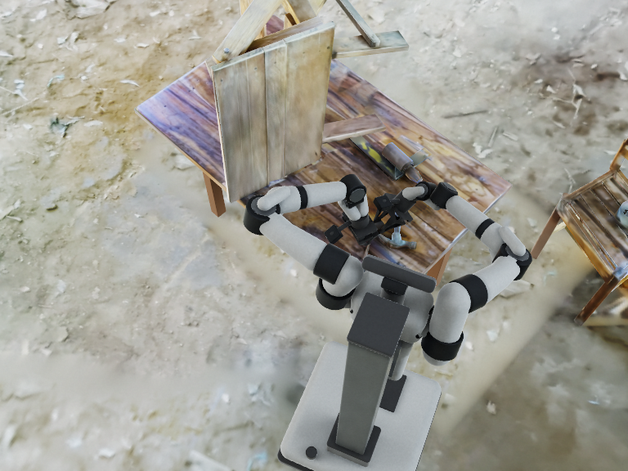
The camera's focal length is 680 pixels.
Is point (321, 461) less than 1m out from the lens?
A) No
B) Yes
A
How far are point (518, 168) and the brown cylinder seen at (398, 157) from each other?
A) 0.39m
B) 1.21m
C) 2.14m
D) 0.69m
B
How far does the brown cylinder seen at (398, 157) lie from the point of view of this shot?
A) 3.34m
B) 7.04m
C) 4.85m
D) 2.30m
D
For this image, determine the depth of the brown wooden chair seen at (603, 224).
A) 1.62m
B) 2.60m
B
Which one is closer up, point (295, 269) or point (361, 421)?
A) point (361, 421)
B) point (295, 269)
A
